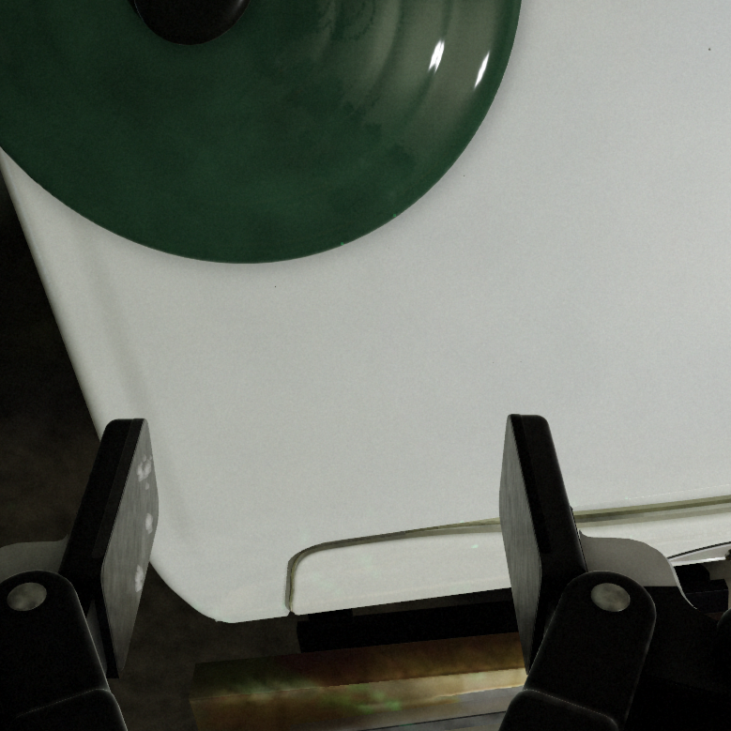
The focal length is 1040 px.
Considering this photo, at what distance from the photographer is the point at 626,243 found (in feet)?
1.54

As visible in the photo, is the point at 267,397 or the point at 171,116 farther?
the point at 267,397

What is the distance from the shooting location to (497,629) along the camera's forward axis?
175.6cm

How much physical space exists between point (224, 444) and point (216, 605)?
15.3 cm

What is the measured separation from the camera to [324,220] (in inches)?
17.94

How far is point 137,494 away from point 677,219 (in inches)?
14.13

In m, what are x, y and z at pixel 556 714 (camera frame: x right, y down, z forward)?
(0.021, 0.038, 0.112)

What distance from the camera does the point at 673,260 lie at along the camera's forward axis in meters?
0.47

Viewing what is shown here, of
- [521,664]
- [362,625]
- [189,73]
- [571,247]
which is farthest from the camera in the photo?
[362,625]

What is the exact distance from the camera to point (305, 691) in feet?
2.57

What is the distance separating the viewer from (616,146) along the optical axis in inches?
17.69

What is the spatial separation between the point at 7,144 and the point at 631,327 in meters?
0.29

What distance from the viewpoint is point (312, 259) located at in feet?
1.56

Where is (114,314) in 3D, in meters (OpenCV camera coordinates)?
(-0.118, -0.024, 0.491)

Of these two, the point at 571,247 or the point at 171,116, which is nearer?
the point at 171,116

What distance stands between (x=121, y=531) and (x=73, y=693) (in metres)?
0.04

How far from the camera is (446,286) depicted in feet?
1.58
